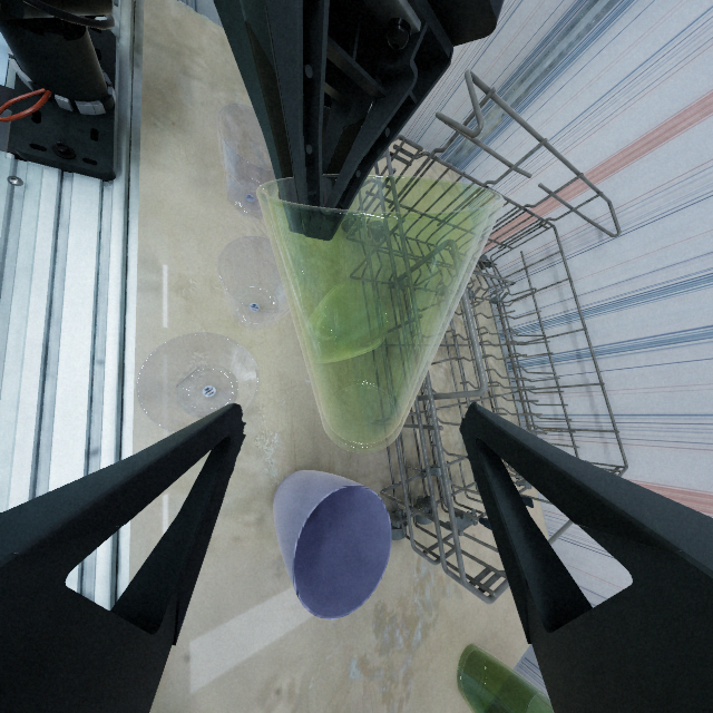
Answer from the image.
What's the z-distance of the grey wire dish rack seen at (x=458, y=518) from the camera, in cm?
~30.3 centimetres
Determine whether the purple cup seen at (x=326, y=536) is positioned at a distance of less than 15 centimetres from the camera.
No
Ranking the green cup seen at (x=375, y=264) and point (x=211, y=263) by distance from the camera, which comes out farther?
Point (x=211, y=263)
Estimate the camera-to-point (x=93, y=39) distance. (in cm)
~26.9 centimetres
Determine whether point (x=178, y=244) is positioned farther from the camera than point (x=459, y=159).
No
